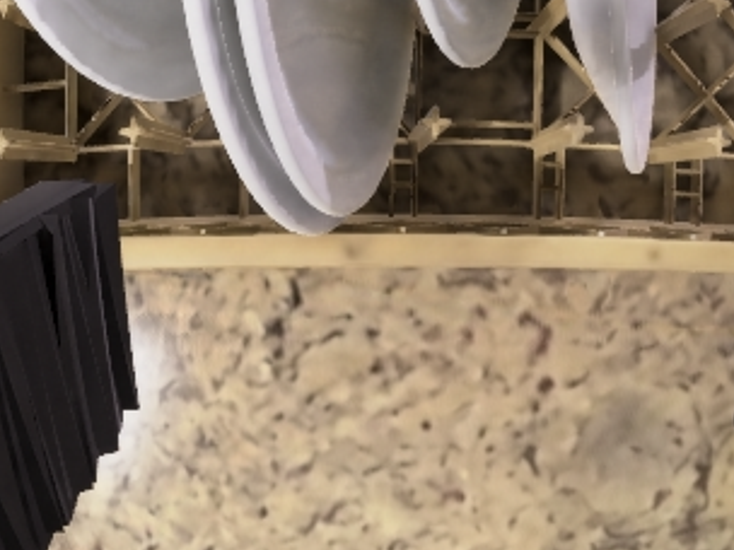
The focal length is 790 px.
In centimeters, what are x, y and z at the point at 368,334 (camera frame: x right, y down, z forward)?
(0.1, 2.9, 39.3)

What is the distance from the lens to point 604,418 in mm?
395

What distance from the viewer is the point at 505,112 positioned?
0.378 meters

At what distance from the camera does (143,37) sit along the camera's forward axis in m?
0.268

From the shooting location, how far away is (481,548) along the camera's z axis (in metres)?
0.405

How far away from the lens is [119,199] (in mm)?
388

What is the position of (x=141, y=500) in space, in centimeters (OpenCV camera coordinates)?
(-12.5, 12.0, 40.7)

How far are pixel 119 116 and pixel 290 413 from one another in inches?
6.90

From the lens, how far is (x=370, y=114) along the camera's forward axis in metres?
0.311

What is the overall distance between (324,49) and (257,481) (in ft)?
0.763

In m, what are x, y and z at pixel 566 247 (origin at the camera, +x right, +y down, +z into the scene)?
(0.071, -0.011, 0.278)

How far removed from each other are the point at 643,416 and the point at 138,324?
26.8cm

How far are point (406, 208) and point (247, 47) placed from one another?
0.691 feet

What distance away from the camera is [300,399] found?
39.8 cm

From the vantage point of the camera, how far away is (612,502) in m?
0.400

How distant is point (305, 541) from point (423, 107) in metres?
0.235

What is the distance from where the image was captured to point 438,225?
0.300 metres
